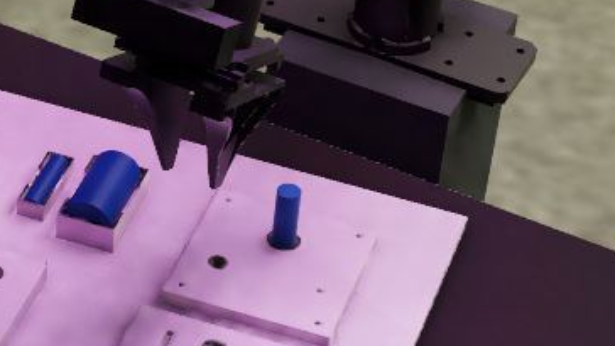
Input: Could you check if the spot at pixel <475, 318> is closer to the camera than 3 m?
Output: yes
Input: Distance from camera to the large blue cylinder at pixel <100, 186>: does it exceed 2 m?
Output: no
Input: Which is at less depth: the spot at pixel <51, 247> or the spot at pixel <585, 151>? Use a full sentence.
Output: Measured from the camera, the closer of the spot at pixel <51, 247> and the spot at pixel <585, 151> is the spot at pixel <51, 247>.
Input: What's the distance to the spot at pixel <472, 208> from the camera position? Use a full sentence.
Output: Along the camera's viewing axis, the spot at pixel <472, 208> is 1.71 m out.
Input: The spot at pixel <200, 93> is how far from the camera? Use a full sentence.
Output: Relative to the camera, the spot at pixel <200, 93> sits at a depth of 1.46 m.
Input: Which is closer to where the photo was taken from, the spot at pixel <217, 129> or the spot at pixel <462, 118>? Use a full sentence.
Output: Of the two, the spot at pixel <217, 129> and the spot at pixel <462, 118>, the one nearest the camera is the spot at pixel <217, 129>.
